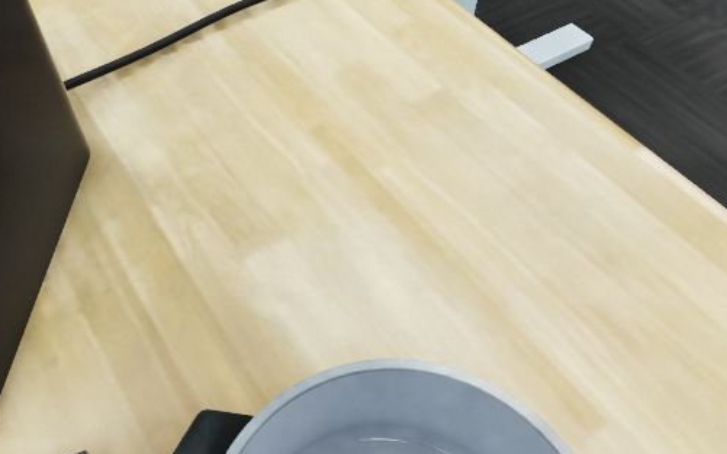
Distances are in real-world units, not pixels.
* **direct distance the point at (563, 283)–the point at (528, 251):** 2.4 centimeters.
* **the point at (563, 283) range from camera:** 31.8 centimeters.
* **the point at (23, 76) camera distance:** 27.5 centimeters.
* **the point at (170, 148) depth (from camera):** 36.2 centimeters.
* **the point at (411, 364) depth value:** 21.8 centimeters.
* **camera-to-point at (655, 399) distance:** 28.3 centimeters.
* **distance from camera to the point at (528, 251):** 33.0 centimeters.
